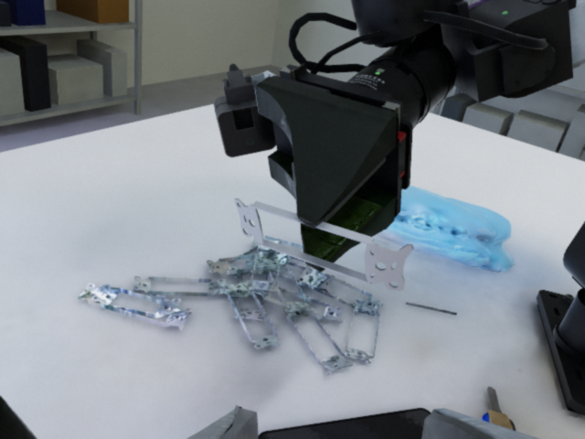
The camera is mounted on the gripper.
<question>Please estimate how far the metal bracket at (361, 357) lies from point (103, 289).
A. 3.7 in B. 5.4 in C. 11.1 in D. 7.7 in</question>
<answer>C</answer>
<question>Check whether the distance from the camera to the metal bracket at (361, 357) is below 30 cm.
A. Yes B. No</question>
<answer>B</answer>
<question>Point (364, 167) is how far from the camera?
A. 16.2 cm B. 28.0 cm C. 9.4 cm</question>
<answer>B</answer>
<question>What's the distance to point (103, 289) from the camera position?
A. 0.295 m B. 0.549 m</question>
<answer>B</answer>
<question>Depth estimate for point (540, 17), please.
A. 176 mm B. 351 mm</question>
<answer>B</answer>
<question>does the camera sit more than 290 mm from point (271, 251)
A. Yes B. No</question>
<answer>A</answer>
